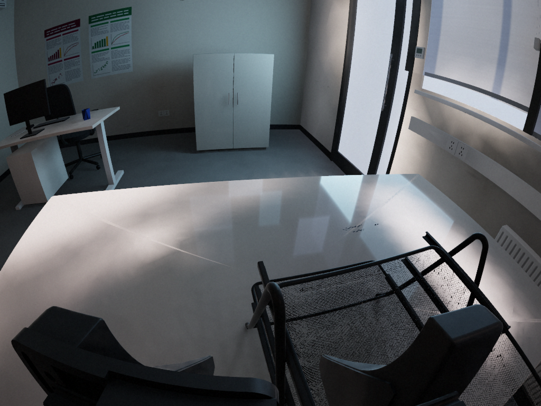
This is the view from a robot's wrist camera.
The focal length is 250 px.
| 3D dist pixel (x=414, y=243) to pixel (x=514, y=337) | 0.413 metres |
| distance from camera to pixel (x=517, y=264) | 0.563 metres |
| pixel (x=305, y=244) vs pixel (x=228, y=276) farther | pixel (x=305, y=244) |
